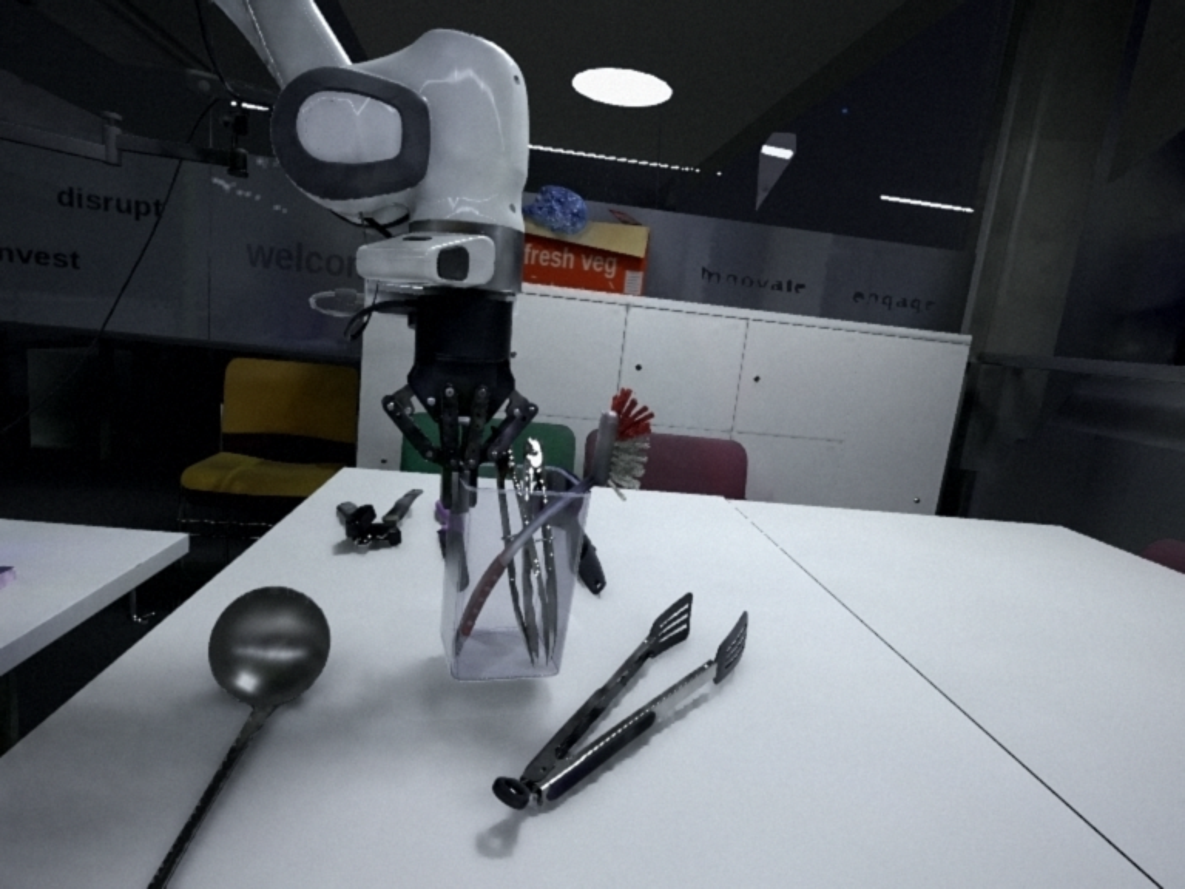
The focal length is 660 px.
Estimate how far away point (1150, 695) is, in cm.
68.9
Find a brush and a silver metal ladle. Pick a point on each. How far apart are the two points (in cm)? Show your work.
Brush: at (608, 432), depth ≈ 52.7 cm
Silver metal ladle: at (258, 667), depth ≈ 53.7 cm
Gap across the image ≈ 34.4 cm
Depth gap = 53.7 − 52.7 = 1.0 cm
Total distance = √(gap across the image² + depth gap²) = √(34.4² + 1.0²) = 34.4 cm
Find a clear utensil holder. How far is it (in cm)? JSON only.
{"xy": [520, 618], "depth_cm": 53.8}
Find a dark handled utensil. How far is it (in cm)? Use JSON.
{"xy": [386, 531], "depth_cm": 86.9}
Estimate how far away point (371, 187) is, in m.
0.458
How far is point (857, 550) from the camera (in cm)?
108.7
